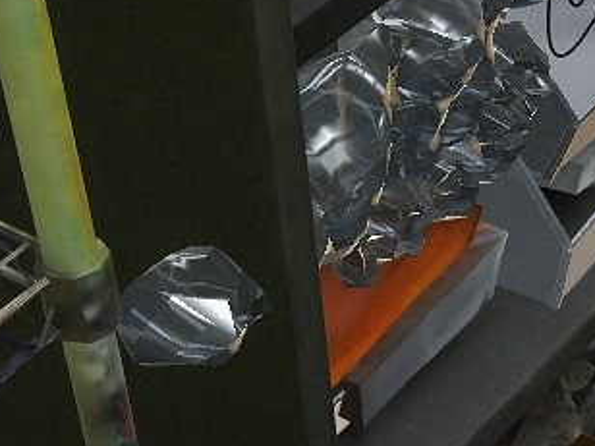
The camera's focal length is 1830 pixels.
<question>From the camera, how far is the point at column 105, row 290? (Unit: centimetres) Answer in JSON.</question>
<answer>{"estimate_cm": 79.5}</answer>
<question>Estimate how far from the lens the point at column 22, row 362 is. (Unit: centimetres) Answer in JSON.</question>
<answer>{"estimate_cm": 78.8}</answer>
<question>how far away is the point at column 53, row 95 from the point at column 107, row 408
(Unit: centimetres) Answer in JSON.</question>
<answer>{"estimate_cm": 16.7}</answer>
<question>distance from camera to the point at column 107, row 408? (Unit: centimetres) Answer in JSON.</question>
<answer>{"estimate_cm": 83.5}</answer>
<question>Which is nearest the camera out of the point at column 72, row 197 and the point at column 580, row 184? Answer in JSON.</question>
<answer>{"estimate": "point at column 72, row 197"}</answer>
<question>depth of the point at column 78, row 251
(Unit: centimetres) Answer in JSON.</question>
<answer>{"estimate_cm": 78.2}</answer>
